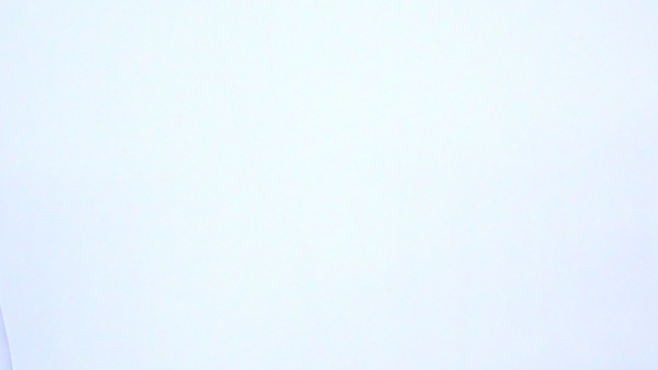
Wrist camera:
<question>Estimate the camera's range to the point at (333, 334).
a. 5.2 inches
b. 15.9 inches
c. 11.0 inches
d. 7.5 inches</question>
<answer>d. 7.5 inches</answer>
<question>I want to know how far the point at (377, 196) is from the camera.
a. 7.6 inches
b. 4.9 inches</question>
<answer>a. 7.6 inches</answer>
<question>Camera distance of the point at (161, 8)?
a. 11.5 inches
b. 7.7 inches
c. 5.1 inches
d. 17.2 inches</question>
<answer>b. 7.7 inches</answer>
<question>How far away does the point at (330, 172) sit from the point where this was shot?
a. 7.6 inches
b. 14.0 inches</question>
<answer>a. 7.6 inches</answer>
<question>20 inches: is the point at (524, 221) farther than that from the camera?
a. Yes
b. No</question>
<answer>b. No</answer>
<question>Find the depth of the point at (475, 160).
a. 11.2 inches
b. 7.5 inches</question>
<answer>b. 7.5 inches</answer>
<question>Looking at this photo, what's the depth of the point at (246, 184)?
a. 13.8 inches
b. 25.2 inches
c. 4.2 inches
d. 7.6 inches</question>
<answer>d. 7.6 inches</answer>
